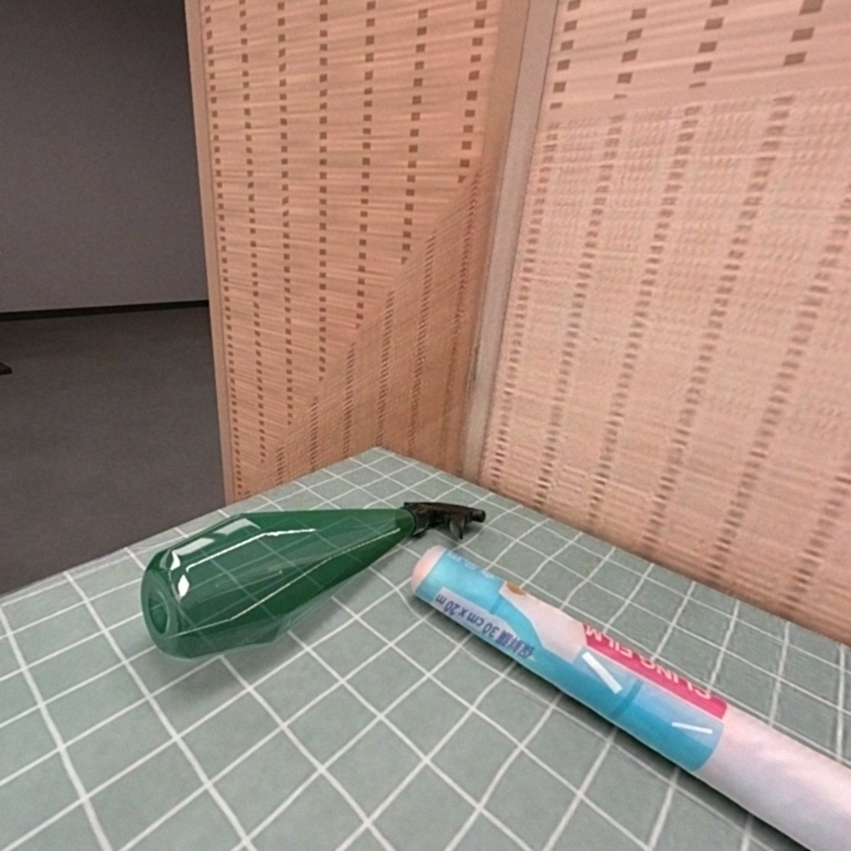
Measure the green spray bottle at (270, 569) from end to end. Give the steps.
True span ≈ 21.3 cm
Opposite edges: (147, 631), (393, 508)
Span in the image = √((393 − 147)² + (631 − 508)²) = 275 px
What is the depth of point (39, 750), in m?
0.277
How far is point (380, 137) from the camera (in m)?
0.597
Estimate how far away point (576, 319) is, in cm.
50.5
